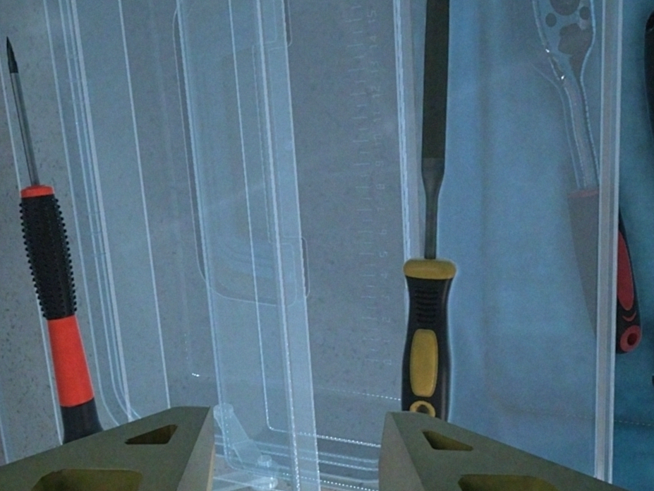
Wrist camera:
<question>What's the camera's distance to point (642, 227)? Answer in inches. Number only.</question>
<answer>9.6</answer>
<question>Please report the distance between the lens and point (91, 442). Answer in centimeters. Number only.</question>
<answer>7.6</answer>
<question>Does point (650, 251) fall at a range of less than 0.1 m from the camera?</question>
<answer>no</answer>
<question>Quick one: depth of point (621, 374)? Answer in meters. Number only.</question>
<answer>0.258</answer>
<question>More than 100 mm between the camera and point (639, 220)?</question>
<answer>yes</answer>
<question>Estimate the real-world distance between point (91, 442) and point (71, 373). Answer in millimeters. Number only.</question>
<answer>156</answer>
